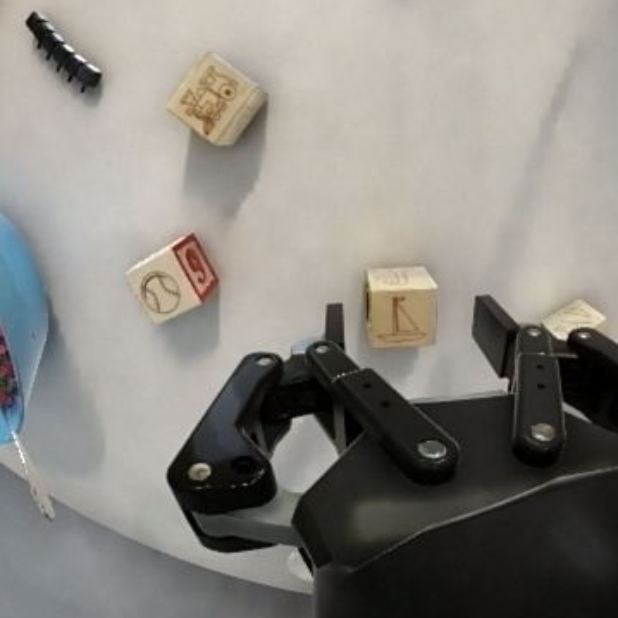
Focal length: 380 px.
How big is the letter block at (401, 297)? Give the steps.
Physical span ≈ 3.9 cm
Opposite edges: (400, 268), (403, 347)
Span in the image = √((403 - 400)² + (347 - 268)²) = 79 px
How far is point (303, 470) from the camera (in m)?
0.236
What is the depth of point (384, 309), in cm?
17.0
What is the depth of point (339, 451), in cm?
10.6
